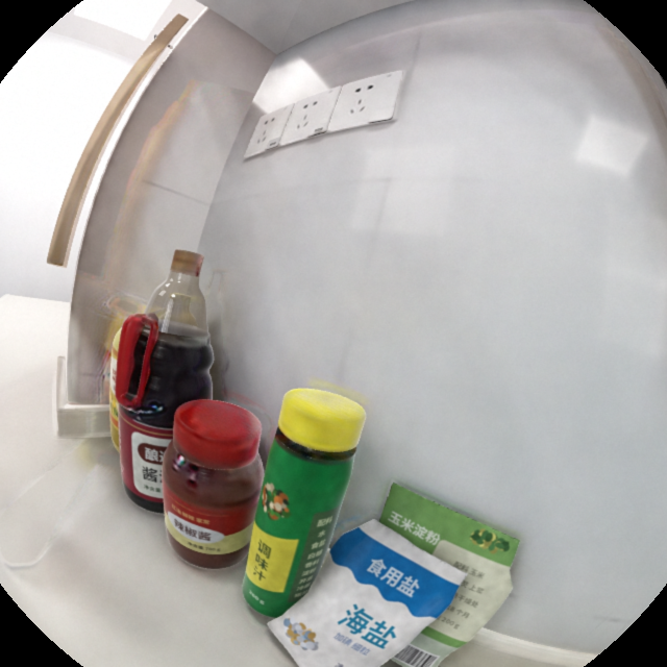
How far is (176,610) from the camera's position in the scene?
0.136 metres

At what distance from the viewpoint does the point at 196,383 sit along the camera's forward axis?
26.6 centimetres

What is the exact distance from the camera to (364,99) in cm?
24.9

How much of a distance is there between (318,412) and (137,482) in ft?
0.833

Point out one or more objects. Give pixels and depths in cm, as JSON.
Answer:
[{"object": "long beige slab", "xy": [132, 84], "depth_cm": 19.5}]

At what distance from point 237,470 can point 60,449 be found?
31.5 cm

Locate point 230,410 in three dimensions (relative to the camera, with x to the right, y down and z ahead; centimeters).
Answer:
(-9.5, 7.1, 24.9)

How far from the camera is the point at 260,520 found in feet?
0.546

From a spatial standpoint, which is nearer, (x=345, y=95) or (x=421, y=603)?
(x=421, y=603)

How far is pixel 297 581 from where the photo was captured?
0.524 ft

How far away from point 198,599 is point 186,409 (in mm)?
184

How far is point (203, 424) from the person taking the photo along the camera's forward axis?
20.5 centimetres

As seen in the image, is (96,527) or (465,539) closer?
(465,539)

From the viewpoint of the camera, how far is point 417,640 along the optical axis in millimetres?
126

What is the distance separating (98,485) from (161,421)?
6.36 inches

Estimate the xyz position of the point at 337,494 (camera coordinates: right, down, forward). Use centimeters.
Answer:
(0.2, 10.1, 16.0)

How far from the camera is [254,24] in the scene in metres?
0.301
